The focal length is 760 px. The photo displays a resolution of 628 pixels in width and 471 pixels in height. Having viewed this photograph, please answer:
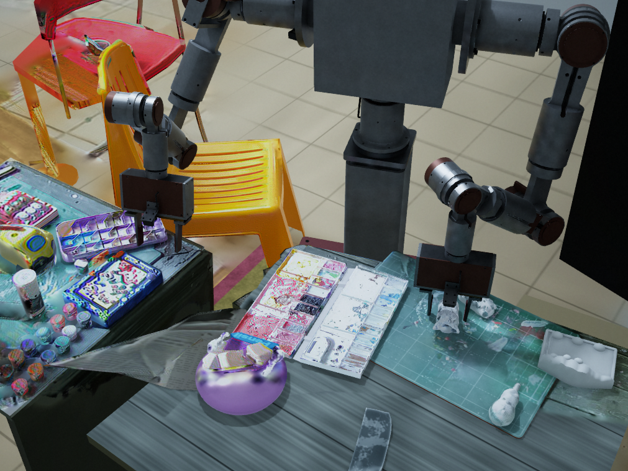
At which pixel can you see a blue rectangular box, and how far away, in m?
[112, 300], 1.811 m

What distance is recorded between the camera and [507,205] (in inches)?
57.64

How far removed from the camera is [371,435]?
4.508 feet

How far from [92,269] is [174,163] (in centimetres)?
35.7

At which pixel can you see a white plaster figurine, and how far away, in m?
(499,412), 1.376 m

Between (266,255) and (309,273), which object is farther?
(266,255)

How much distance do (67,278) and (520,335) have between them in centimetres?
111.3

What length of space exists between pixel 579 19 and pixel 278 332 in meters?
0.854

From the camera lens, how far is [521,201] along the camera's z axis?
1.502m

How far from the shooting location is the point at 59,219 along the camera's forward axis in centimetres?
209.5

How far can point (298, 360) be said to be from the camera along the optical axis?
1.510 meters

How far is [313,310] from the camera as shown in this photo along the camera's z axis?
1609 millimetres

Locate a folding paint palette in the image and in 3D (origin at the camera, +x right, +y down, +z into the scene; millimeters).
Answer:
(303, 300), at (-23, 140, 1632)

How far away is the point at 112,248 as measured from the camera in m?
1.966

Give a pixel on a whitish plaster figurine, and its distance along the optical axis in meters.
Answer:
(449, 321), 1.550 meters

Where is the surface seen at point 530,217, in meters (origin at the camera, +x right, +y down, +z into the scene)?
(0.433, -0.035, 1.514)

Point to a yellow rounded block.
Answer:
(23, 245)

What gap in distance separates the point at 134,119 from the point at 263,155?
3.725 feet

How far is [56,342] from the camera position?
5.620 ft

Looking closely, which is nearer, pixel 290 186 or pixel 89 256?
pixel 89 256

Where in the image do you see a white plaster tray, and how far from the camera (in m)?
[560, 349], 1.510 m

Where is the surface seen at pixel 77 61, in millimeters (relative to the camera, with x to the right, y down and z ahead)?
(-871, -639, 2785)

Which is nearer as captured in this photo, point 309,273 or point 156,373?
point 156,373
